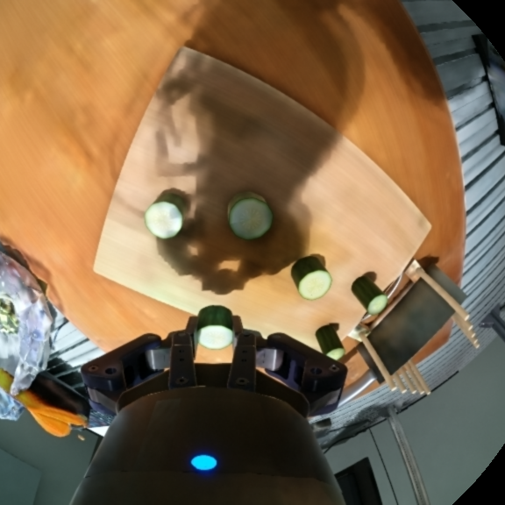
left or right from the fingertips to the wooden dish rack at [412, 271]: right
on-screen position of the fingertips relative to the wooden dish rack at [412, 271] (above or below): below
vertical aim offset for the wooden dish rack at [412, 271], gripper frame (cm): up: 3.3
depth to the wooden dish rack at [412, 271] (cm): 24.0
